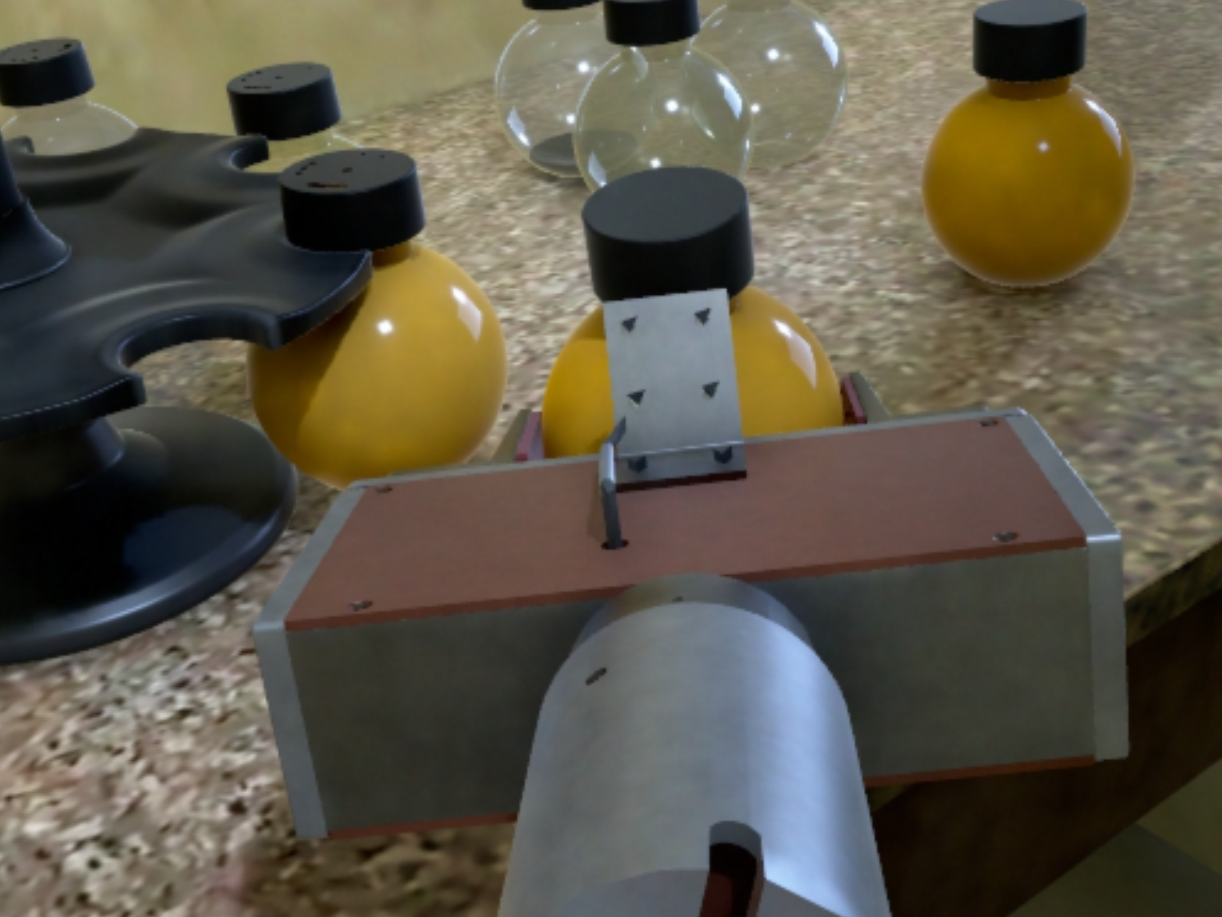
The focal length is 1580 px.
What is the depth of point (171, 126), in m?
0.84
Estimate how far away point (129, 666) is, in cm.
45.7
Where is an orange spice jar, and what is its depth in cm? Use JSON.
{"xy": [1035, 188], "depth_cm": 57.9}
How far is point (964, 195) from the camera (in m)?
0.59
